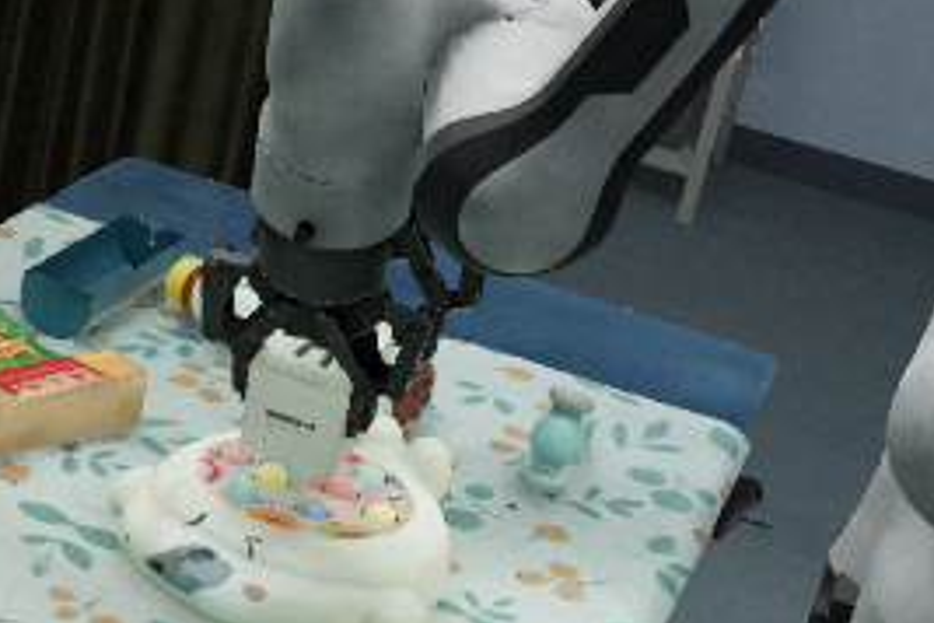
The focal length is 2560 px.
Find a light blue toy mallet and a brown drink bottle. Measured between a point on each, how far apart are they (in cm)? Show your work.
Light blue toy mallet: pixel (547, 449), depth ≈ 177.8 cm
Brown drink bottle: pixel (99, 390), depth ≈ 170.2 cm
Gap in the image plane ≈ 30.6 cm
Depth gap = 177.8 − 170.2 = 7.6 cm
Total distance = √(gap in the image plane² + depth gap²) = √(30.6² + 7.6²) = 31.5 cm
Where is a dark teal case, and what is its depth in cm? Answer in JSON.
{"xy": [113, 250], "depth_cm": 200.0}
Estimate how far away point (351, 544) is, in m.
1.554
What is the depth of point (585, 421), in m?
1.856
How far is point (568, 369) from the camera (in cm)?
203.4
